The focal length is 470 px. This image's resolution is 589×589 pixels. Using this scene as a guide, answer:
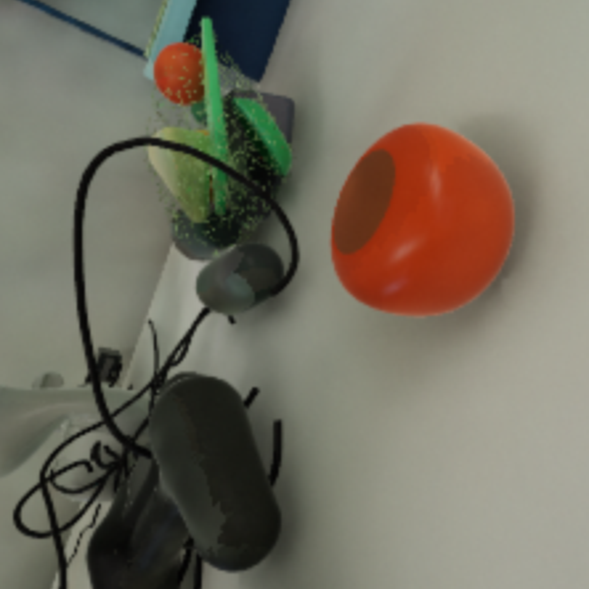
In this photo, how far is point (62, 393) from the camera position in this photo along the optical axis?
0.458 m

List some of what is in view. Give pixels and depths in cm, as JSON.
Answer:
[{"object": "dark gray ellipsoid", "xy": [242, 293], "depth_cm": 27.3}, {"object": "dark gray game controller", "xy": [168, 502], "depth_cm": 24.4}, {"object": "green toy", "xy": [258, 112], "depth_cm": 28.0}]

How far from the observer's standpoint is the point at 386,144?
126 millimetres

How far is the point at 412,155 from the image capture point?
0.376 feet

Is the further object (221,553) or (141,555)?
(141,555)

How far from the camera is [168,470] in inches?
9.08

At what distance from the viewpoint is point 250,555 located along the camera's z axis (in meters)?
0.200

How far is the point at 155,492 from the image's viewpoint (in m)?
0.259

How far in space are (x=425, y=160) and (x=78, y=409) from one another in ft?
1.361

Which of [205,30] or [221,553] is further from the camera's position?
[205,30]

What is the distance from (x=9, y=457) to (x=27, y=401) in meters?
0.044

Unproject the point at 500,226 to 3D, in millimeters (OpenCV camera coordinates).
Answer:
(56, -18, 113)

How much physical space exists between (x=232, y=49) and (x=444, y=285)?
0.449m

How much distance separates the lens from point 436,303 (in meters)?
0.122

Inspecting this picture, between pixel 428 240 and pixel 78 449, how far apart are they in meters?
0.423

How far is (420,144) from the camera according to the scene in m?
0.115

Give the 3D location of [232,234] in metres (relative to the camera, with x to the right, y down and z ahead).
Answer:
(-0.036, -0.046, 0.357)
